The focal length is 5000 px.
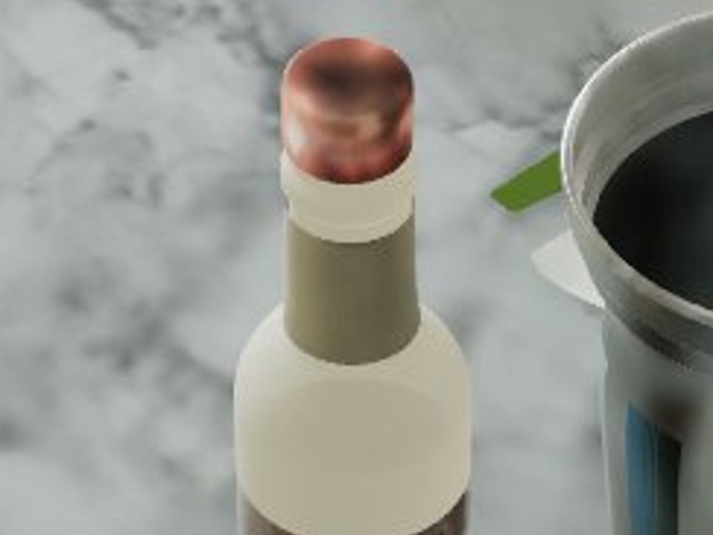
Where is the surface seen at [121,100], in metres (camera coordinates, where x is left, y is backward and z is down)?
(0.054, -1.155, -0.038)

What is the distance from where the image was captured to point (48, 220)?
3.692 ft

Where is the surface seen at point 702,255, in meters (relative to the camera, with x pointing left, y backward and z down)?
(-0.071, -1.020, -0.002)

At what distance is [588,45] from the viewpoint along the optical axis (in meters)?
1.170

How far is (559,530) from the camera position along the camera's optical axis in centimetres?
105.6

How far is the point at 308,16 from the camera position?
1177 millimetres

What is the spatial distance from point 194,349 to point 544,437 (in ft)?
0.265

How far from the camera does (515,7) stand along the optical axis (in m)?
1.180

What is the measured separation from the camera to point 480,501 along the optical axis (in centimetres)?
106.2

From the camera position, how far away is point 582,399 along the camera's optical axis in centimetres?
108.5

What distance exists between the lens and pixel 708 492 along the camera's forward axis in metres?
0.969

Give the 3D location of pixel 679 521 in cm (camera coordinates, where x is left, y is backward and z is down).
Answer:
(-6.4, -98.1, 5.0)

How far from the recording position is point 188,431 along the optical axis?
1.077 meters

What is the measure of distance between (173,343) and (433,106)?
9.8cm
